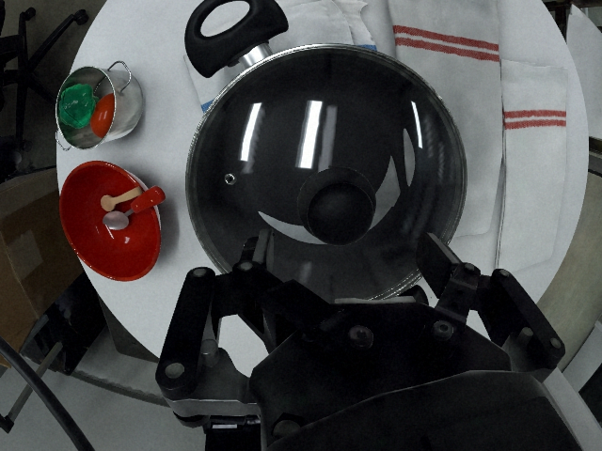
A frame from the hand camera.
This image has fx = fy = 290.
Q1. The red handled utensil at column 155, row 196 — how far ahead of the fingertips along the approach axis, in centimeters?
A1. Still 8.0 centimeters.

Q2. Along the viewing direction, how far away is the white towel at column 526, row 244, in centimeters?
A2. Looks like 36.7 centimeters.

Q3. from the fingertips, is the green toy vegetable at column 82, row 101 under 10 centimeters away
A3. No.

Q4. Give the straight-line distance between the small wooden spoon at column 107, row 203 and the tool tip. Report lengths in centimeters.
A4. 32.8 centimeters from the fingertips.

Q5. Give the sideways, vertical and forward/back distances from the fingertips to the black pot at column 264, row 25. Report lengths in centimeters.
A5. Move 5.2 centimeters to the left, 13.8 centimeters up and 7.0 centimeters forward.

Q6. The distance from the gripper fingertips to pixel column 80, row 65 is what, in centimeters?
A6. Pixel column 80, row 65 is 40.0 centimeters away.

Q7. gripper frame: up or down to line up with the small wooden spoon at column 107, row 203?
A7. In the tool frame, the vertical direction toward the small wooden spoon at column 107, row 203 is down.

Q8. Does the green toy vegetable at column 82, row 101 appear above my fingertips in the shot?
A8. Yes.

